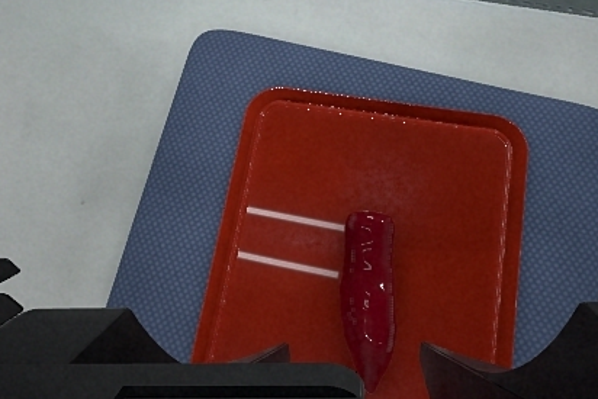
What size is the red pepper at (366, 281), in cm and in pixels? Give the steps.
True size ≈ 12.9 cm
Opposite edges: (365, 210), (370, 394)
Size in pixels = sqrt((370 - 365)^2 + (394 - 210)^2) = 184 px
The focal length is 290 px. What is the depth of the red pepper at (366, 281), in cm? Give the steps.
Distance from the camera = focal length * true size / size in pixels = 290 * 12.9 / 184 = 20.3 cm
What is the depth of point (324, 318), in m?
0.229
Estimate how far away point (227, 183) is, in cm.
28.0
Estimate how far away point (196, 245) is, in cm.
27.2
